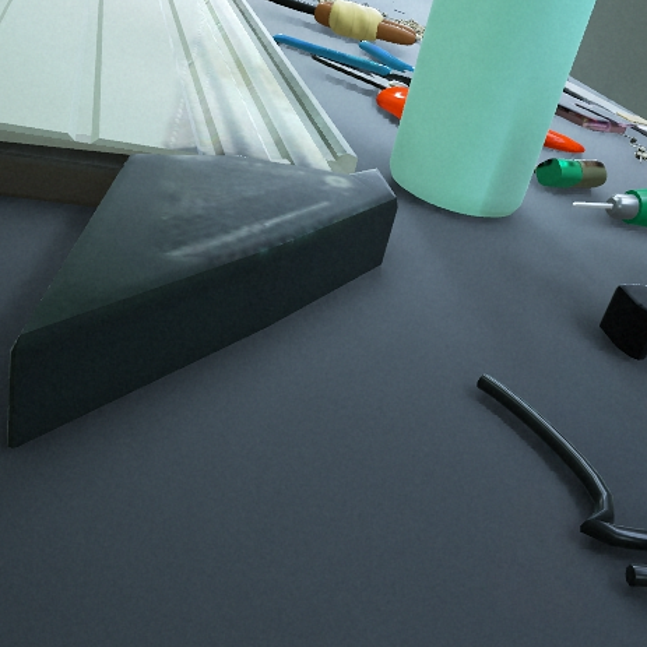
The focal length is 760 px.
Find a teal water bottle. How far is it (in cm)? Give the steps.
Location: (481, 158)
Edges: (416, 61), (554, 111)
Size in the image = √((554 - 416)² + (111 - 61)²) = 147 px
True size ≈ 5.7 cm
Distance = focal length · true size / size in the image = 760 · 5.7 / 147 = 29.5 cm
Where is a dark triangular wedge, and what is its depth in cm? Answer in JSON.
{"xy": [186, 228], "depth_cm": 17.4}
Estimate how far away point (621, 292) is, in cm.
24.1
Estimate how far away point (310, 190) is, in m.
0.217
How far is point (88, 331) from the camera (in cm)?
13.7
